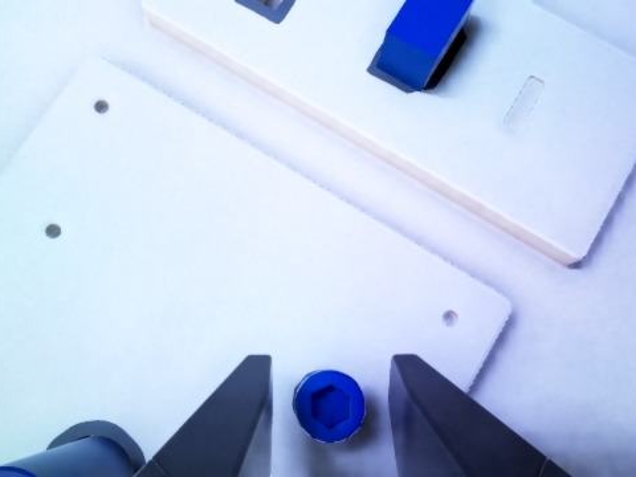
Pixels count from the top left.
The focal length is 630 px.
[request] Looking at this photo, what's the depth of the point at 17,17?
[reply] Estimated at 15.4 centimetres.
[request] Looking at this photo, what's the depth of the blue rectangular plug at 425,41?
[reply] Estimated at 13.0 centimetres.
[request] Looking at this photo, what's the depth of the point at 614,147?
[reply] Estimated at 14.4 centimetres.
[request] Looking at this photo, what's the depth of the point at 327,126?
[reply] Estimated at 14.9 centimetres.
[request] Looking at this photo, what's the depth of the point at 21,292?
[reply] Estimated at 13.2 centimetres.
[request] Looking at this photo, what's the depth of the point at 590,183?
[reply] Estimated at 14.2 centimetres.
